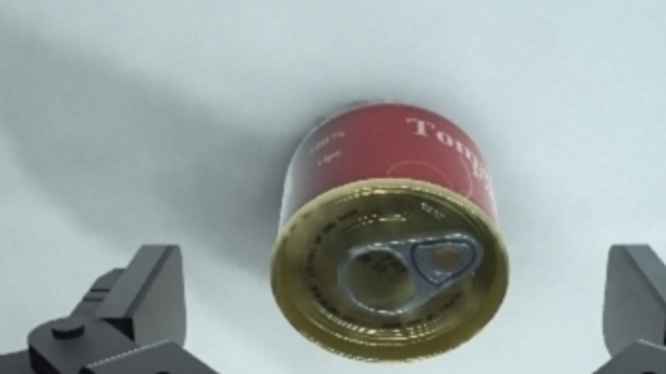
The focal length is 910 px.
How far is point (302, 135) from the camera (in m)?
0.22
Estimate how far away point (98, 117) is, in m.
0.22
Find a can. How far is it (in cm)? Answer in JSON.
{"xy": [371, 229], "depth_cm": 19.5}
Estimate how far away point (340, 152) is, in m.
0.20
